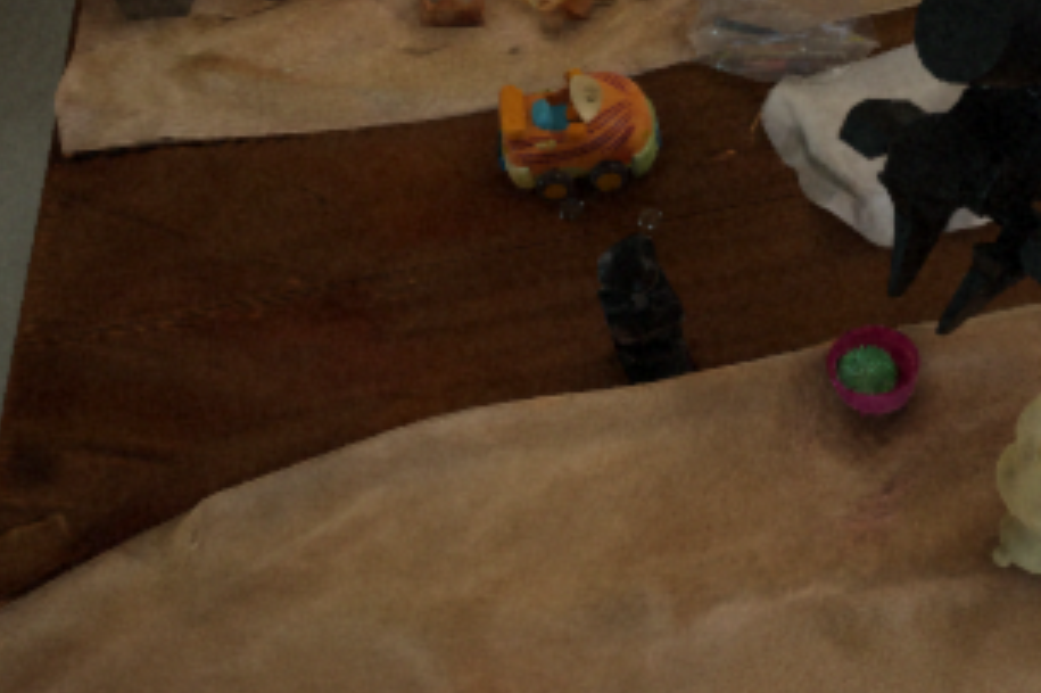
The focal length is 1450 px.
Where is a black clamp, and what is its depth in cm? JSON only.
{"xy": [629, 305], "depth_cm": 96.1}
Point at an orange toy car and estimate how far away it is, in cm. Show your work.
Pixel: (575, 114)
Edges: (499, 148), (654, 117)
Size in pixels = √((654 - 499)² + (148 - 117)²) = 158 px
Real size ≈ 12.1 cm
Distance = focal length × real size / size in pixels = 1450 × 12.1 / 158 = 111.0 cm
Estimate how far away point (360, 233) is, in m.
1.144
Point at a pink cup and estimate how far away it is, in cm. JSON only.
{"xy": [892, 336], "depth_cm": 95.5}
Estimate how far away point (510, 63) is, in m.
1.215
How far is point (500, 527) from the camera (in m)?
0.957
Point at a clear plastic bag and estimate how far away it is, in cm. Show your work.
Pixel: (793, 11)
Edges: (697, 16), (866, 6)
Size in pixels = √((866 - 697)² + (16 - 6)²) = 169 px
Real size ≈ 13.3 cm
Distance = focal length × real size / size in pixels = 1450 × 13.3 / 169 = 114.1 cm
